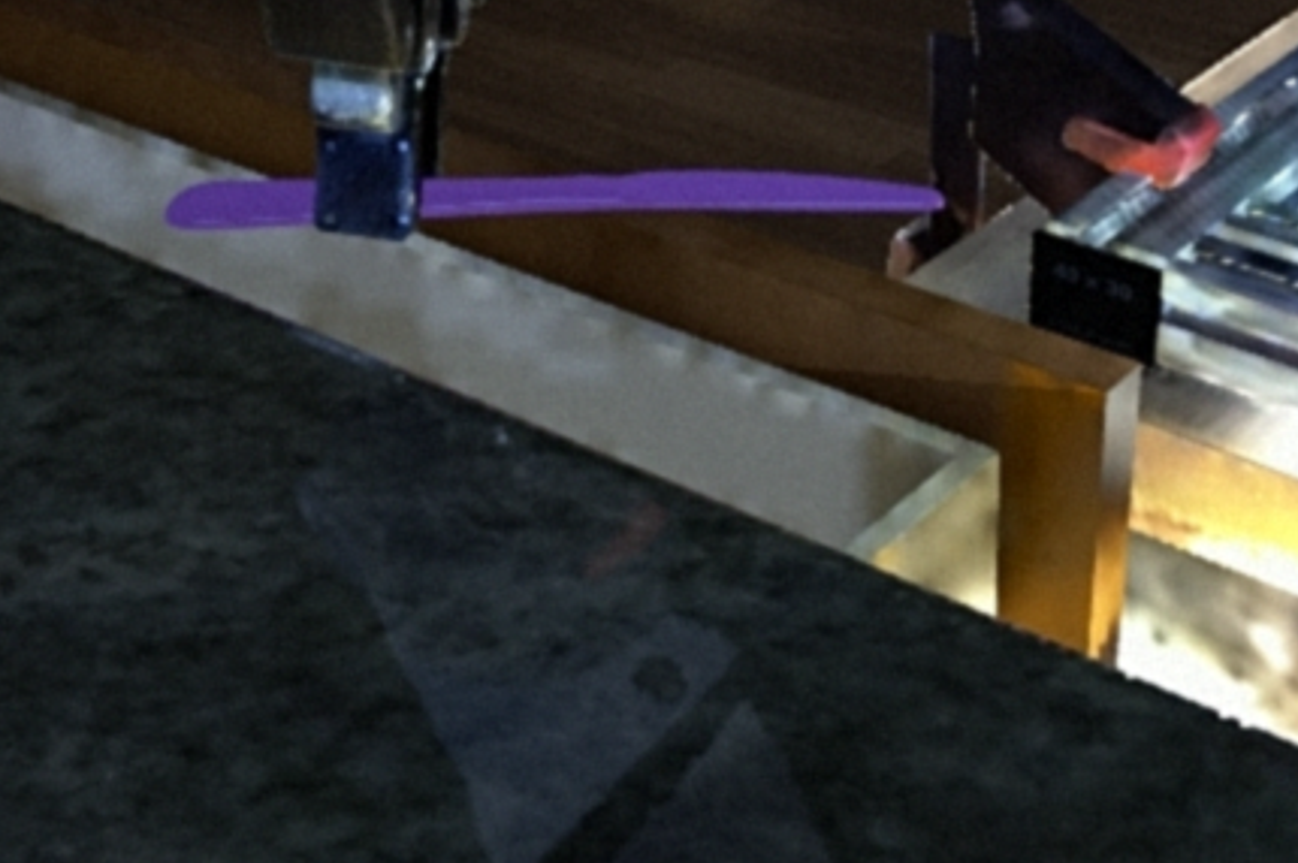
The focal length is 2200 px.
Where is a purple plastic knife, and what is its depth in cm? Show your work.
Location: (635, 194)
Edge pixels: (423, 196), (929, 189)
Size in the image = sqrt((929 - 423)^2 + (196 - 189)^2) = 506 px
True size: about 11.2 cm
Distance from the camera = focal length * true size / size in the image = 2200 * 11.2 / 506 = 48.7 cm
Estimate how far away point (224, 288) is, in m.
0.677
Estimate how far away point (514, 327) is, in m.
0.603
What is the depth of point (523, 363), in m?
0.607
